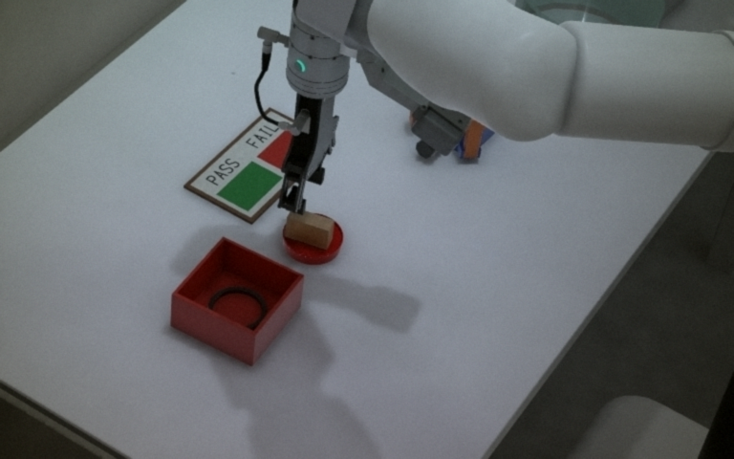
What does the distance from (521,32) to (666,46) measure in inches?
4.53

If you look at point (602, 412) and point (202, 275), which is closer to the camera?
point (202, 275)

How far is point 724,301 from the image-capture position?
2.79m

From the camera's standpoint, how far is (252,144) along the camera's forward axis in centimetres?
183.3

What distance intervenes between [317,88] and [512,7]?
342 millimetres

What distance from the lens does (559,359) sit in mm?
1696

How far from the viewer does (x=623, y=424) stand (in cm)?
224.9

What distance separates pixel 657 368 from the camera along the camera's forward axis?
2671 mm

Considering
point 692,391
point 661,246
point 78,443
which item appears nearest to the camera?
point 78,443

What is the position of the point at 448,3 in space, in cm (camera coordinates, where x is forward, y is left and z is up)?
(126.9, -6.0, 16.6)

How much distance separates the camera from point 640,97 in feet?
4.04

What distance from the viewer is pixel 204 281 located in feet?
5.48

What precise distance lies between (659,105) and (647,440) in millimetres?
1071

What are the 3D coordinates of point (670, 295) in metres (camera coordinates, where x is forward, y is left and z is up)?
(2.785, -0.488, -0.105)

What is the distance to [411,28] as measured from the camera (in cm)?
128.7

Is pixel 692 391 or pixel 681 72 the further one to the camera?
pixel 692 391

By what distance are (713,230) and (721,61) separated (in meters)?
1.69

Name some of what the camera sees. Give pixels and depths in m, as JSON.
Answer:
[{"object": "red open box", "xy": [271, 276], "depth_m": 1.672}, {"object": "seal", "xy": [210, 304], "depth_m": 1.661}]
